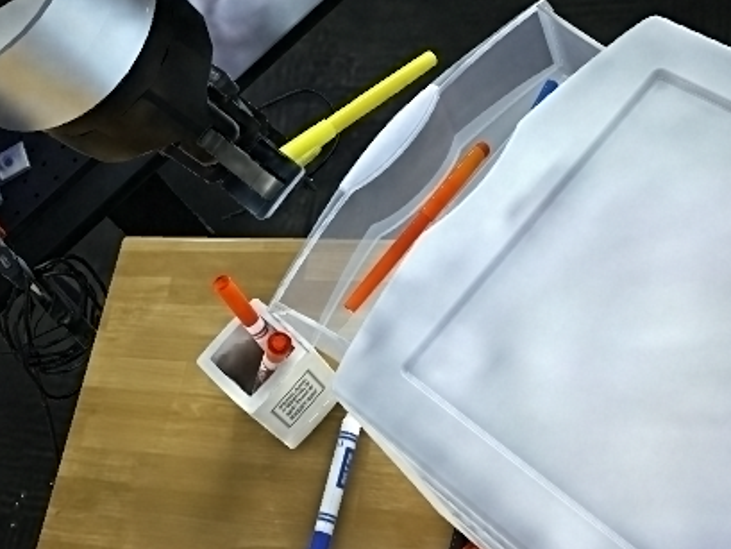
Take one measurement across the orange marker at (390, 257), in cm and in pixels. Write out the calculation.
Real span ~ 7.4 cm
Opposite edges: (348, 309), (425, 216)
Span in the image = sqrt((425 - 348)**2 + (309 - 216)**2) = 121 px
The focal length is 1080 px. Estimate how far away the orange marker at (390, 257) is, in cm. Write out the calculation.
Distance = focal length * real span / span in the image = 1080 * 7.4 / 121 = 66.0 cm
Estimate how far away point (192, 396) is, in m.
0.924
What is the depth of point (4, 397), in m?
1.925
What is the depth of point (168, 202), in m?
1.235
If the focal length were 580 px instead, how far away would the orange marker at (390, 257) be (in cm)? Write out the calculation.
Distance = focal length * real span / span in the image = 580 * 7.4 / 121 = 35.5 cm
